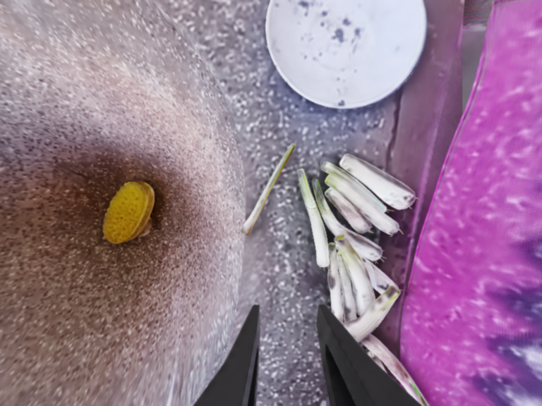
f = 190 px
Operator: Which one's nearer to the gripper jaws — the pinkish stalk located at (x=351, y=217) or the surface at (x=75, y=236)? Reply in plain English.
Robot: The pinkish stalk located at (x=351, y=217) is the nearer one.
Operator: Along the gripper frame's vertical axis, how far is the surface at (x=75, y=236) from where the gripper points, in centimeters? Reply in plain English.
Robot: For the arm to point straight at the surface at (x=75, y=236), its up/down shift in the gripper's own frame is 10 centimetres down.
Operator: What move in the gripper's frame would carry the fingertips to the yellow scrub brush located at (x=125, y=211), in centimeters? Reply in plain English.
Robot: The hand-frame displacement from the fingertips to the yellow scrub brush located at (x=125, y=211) is 27 centimetres to the left, 6 centimetres down and 25 centimetres forward.
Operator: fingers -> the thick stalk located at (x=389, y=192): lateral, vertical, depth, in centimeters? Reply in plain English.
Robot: 7 centimetres to the right, 4 centimetres up and 6 centimetres forward, gripper frame.
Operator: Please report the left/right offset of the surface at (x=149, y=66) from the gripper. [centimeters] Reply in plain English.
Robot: My estimate is 13 centimetres to the left.
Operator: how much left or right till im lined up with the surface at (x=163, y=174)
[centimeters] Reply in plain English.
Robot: I'd say 21 centimetres to the left.
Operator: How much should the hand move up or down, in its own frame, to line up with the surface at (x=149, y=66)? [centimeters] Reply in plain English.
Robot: The TCP, moving up or down in the gripper frame to center on the surface at (x=149, y=66), needs to go 14 centimetres up.
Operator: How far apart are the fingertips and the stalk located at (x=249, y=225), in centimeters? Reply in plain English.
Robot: 7 centimetres from the fingertips.
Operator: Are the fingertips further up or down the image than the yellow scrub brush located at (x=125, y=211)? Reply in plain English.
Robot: The fingertips are further down in the image.
